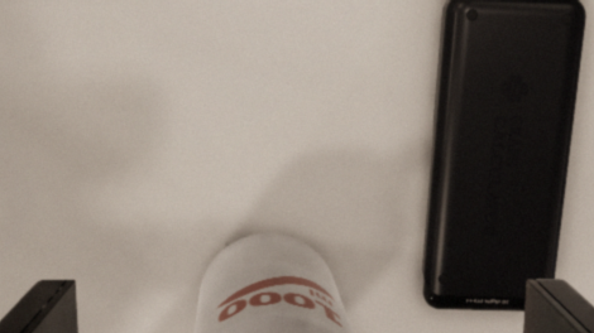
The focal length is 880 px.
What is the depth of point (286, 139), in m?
0.558
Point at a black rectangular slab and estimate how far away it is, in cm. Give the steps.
Pixel: (496, 244)
Endpoints: (432, 141), (569, 152)
Apparent size = √((569 - 432)² + (152 - 141)²) = 137 px
Actual size ≈ 8.6 cm
Depth = focal length × actual size / apparent size = 880 × 8.6 / 137 = 55.2 cm
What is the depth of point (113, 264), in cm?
57.2
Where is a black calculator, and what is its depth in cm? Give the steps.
Pixel: (507, 307)
Endpoints: (422, 291), (521, 311)
Apparent size = √((521 - 422)² + (311 - 291)²) = 101 px
Actual size ≈ 6.8 cm
Depth = focal length × actual size / apparent size = 880 × 6.8 / 101 = 59.2 cm
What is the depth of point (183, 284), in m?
0.577
